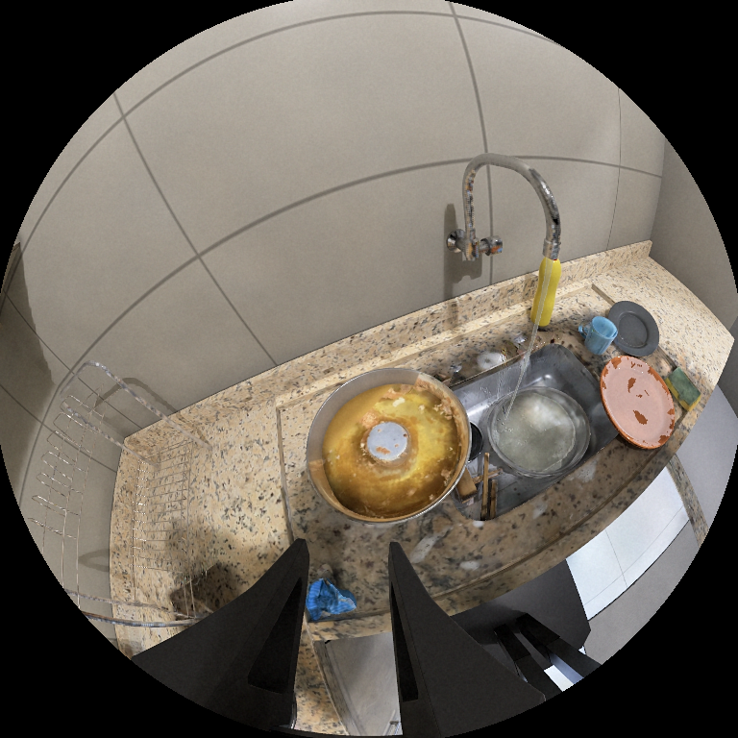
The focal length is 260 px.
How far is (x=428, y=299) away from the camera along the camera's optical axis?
1.888 feet

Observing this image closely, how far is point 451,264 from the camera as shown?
52.0 centimetres

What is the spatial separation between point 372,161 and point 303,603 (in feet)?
1.65

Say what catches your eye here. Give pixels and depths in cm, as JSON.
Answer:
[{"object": "ring pan", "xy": [405, 468], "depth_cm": 42.8}, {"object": "blue cloth", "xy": [323, 594], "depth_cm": 32.6}, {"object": "metal dish rack", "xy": [114, 377], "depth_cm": 34.2}, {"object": "bowl", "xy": [533, 419], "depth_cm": 55.4}, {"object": "pink plate", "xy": [635, 408], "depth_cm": 35.8}]

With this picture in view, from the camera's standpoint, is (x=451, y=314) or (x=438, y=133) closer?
(x=438, y=133)

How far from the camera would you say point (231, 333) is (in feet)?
1.64

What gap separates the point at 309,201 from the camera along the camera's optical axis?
0.36 m

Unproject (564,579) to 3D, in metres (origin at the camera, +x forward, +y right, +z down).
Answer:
(0.568, 0.774, 0.835)

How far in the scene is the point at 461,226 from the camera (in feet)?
1.49

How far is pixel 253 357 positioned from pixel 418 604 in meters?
0.59

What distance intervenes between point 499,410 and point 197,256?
2.450 ft

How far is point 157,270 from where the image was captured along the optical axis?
34.4 centimetres

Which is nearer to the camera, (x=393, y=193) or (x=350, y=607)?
(x=350, y=607)

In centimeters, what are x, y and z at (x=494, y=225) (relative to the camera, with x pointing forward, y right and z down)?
(46.4, 27.6, -31.6)

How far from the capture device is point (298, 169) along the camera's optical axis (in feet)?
1.03

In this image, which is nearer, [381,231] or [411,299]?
[381,231]

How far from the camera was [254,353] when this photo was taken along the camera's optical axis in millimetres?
553

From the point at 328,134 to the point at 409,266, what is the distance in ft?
1.00
